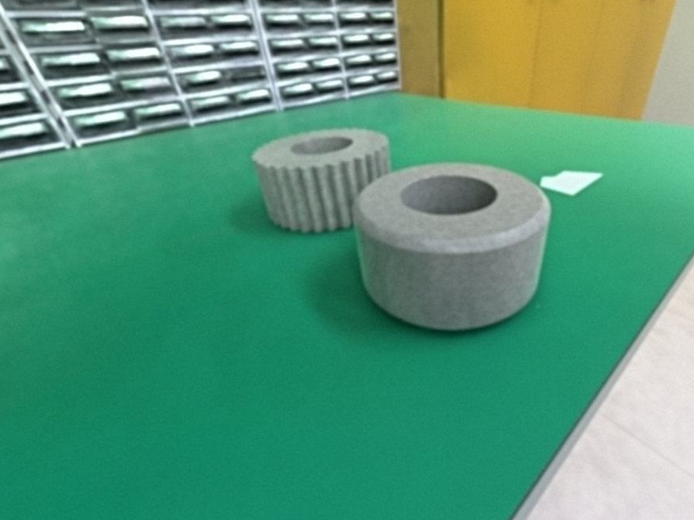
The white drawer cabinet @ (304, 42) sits 0.664 meters from the camera.
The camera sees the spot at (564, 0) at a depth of 0.956 meters.
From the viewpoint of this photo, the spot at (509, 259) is 0.125 meters away.
